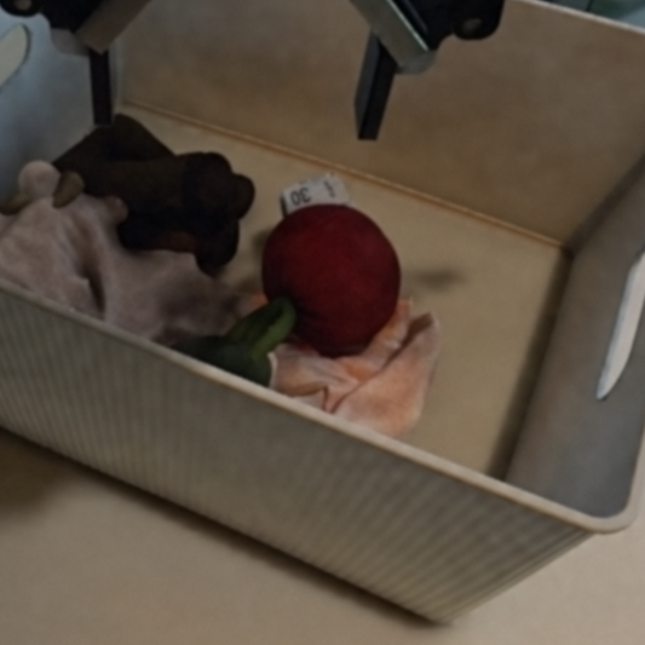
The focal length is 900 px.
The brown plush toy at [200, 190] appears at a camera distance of 49 cm.
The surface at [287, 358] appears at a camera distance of 49 cm.
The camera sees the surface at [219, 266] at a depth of 57 cm.
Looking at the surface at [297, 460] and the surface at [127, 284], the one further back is the surface at [127, 284].
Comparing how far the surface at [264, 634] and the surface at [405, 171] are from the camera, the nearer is the surface at [264, 634].
